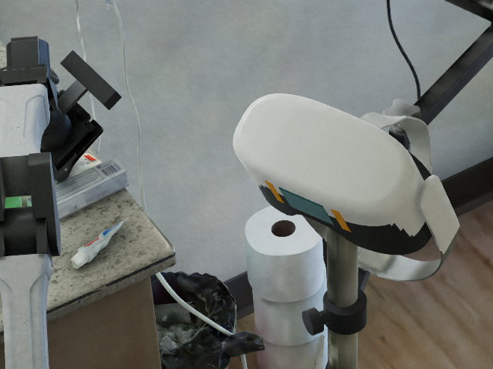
Prompt: Edge to edge, how wide is the headset?
Response: Approx. 0.24m.

Prompt: which of the long white toothpaste box at pixel (85, 184) and the headset does the camera see from farther away
Response: The long white toothpaste box.

Prompt: What's the z-distance of the toothpaste tube at pixel (93, 246) from the camera?
Response: Approx. 2.79m.

